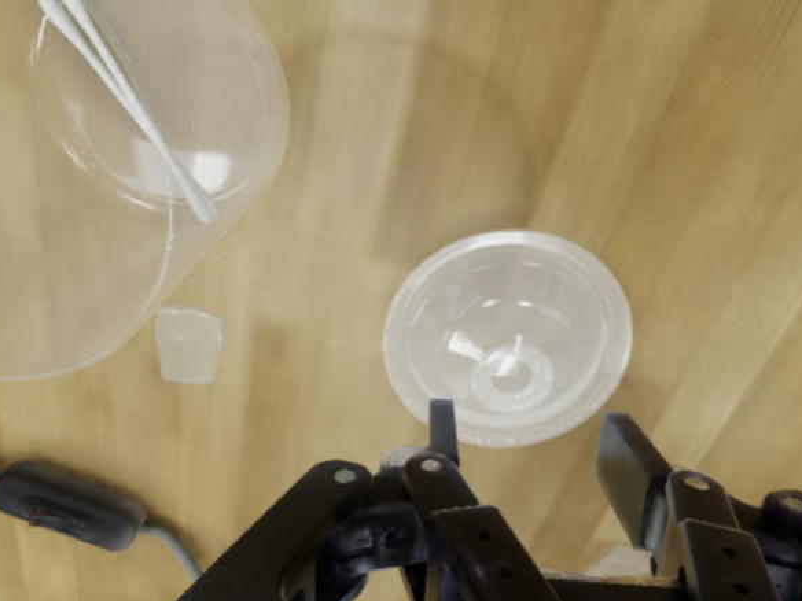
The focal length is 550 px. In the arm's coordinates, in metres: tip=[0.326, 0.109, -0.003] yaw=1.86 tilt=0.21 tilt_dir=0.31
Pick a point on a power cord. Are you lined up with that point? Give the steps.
Power cord: pixel (46, 502)
Where the gripper would land: (515, 391)
Error right in the picture ≈ -0.195 m
Error up in the picture ≈ -0.089 m
Picture right, in the arm's axes = (cos(yaw), sin(yaw)) = (cos(1.86), sin(1.86)) = (-0.285, 0.958)
Picture up, in the arm's axes = (-sin(yaw), cos(yaw)) = (-0.958, -0.285)
Move = error right * picture right + error up * picture up = -0.195 * (-0.285, 0.958) + (-0.089) * (-0.958, -0.285) = (0.141, -0.161) m
Target = tip + move = (0.326, 0.109) + (0.141, -0.161) = (0.467, -0.052) m
Distance to move = sqrt(0.141^2 + (-0.161)^2) = 0.214 m
Lined up (within 0.02 m)? 0.214 >= 0.02, so no
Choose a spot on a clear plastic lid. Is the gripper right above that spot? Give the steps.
Clear plastic lid: pixel (504, 325)
Where the gripper would land: (515, 391)
Error right in the picture ≈ -0.006 m
Error up in the picture ≈ 0.019 m
Picture right, in the arm's axes = (cos(yaw), sin(yaw)) = (cos(1.86), sin(1.86)) = (-0.285, 0.958)
Picture up, in the arm's axes = (-sin(yaw), cos(yaw)) = (-0.958, -0.285)
Move = error right * picture right + error up * picture up = -0.006 * (-0.285, 0.958) + 0.019 * (-0.958, -0.285) = (-0.016, -0.011) m
Target = tip + move = (0.326, 0.109) + (-0.016, -0.011) = (0.310, 0.098) m
Distance to move = sqrt((-0.016)^2 + (-0.011)^2) = 0.019 m
Lined up (within 0.02 m)? 0.019 < 0.02, so yes
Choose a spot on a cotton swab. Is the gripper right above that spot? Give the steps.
Cotton swab: pixel (56, 13)
Where the gripper would land: (515, 391)
Error right in the picture ≈ -0.142 m
Error up in the picture ≈ 0.103 m
Picture right, in the arm's axes = (cos(yaw), sin(yaw)) = (cos(1.86), sin(1.86)) = (-0.285, 0.958)
Picture up, in the arm's axes = (-sin(yaw), cos(yaw)) = (-0.958, -0.285)
Move = error right * picture right + error up * picture up = -0.142 * (-0.285, 0.958) + 0.103 * (-0.958, -0.285) = (-0.058, -0.165) m
Target = tip + move = (0.326, 0.109) + (-0.058, -0.165) = (0.268, -0.056) m
Distance to move = sqrt((-0.058)^2 + (-0.165)^2) = 0.175 m
Lined up (within 0.02 m)? 0.175 >= 0.02, so no
